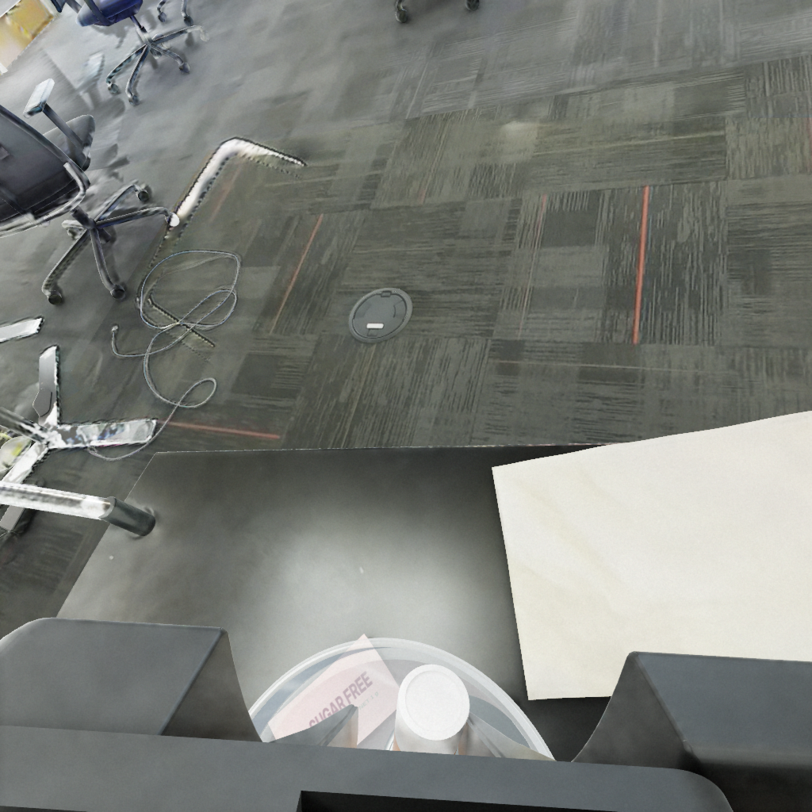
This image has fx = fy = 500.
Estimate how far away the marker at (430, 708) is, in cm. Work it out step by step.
Real size ≈ 1.8 cm
Edge pixels: (397, 705), (468, 713)
Size in the image = √((468 - 397)² + (713 - 705)²) = 71 px
Depth = focal length × real size / size in the image = 500 × 1.8 / 71 = 12.7 cm
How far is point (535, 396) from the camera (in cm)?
138.8
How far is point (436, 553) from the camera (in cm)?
25.5
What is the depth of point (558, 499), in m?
0.246
